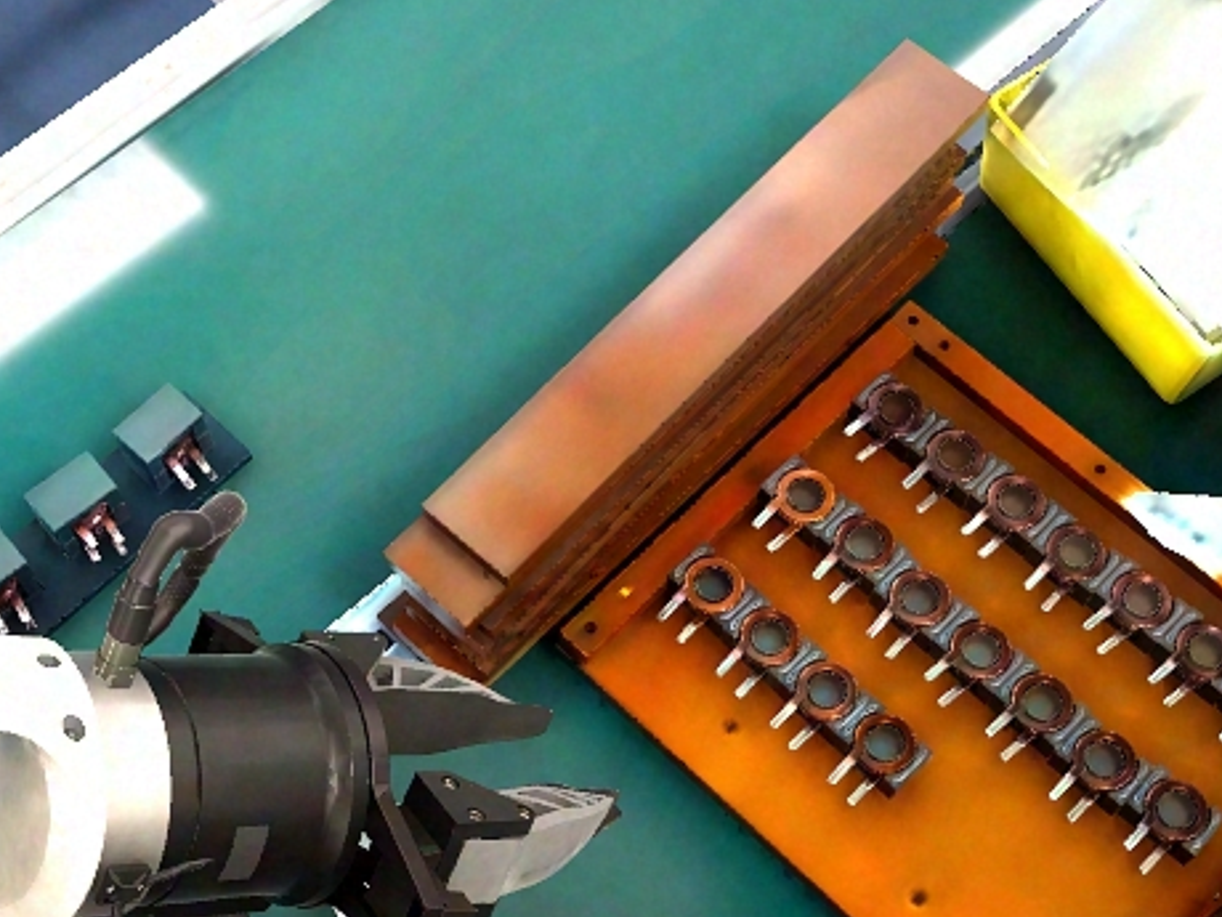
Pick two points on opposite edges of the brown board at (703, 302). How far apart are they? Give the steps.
Actual size ≈ 4.9 cm
Opposite edges: (667, 266), (748, 348)
Apparent size = √((748 − 667)² + (348 − 266)²) = 115 px
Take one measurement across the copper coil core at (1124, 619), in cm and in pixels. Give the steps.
Actual size ≈ 4.1 cm
Opposite edges: (1097, 652), (1159, 579)
Apparent size = √((1159 − 1097)² + (652 − 579)²) = 96 px
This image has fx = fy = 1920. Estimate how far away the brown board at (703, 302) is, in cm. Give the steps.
Distance = focal length × actual size / apparent size = 1920 × 4.9 / 115 = 81.8 cm
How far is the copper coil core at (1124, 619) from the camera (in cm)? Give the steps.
Distance = focal length × actual size / apparent size = 1920 × 4.1 / 96 = 82.0 cm
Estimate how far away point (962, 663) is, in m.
0.789
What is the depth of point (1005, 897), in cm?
76.3
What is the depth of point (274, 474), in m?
0.857
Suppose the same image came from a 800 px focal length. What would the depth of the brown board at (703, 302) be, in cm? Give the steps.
Distance = focal length × actual size / apparent size = 800 × 4.9 / 115 = 34.1 cm
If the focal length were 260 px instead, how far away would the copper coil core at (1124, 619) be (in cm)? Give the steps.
Distance = focal length × actual size / apparent size = 260 × 4.1 / 96 = 11.1 cm
